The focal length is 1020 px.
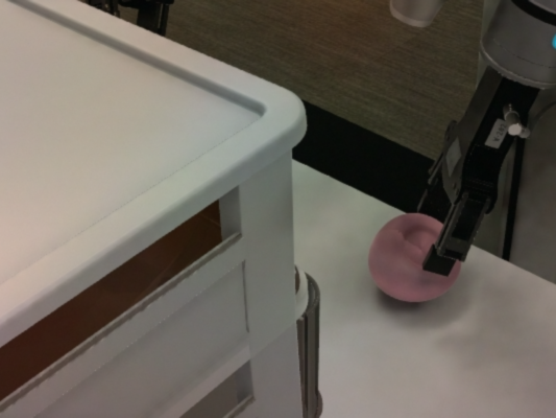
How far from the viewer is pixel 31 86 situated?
0.45 m

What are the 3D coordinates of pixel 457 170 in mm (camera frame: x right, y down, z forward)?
(119, -25, 676)

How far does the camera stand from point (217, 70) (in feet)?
1.45

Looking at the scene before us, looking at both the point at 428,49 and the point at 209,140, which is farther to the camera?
the point at 428,49

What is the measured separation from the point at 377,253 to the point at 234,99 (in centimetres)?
32.7

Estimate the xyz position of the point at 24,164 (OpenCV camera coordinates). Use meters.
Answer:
(-0.100, -0.017, 0.399)

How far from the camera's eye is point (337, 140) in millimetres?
2248

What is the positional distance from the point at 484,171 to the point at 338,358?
0.533ft

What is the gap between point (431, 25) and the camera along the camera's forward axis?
8.688 ft

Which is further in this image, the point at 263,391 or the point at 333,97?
the point at 333,97

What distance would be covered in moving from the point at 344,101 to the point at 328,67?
16.7 centimetres

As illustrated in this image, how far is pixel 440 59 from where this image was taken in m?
2.51

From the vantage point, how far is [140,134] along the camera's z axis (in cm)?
41.2

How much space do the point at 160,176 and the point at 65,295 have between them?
0.226 feet

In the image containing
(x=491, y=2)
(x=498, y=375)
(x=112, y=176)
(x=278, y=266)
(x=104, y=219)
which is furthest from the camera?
(x=491, y=2)

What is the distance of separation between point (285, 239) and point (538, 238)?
2.547 feet

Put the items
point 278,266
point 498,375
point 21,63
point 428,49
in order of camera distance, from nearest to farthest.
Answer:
1. point 278,266
2. point 21,63
3. point 498,375
4. point 428,49

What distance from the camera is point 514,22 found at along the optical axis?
614 millimetres

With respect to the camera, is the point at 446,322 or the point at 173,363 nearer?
the point at 173,363

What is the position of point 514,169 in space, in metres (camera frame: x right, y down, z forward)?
(0.261, -0.043, 1.129)

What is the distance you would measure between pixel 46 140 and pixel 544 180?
2.594ft

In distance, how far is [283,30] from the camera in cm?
266.9

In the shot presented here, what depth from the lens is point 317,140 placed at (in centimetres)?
225.2
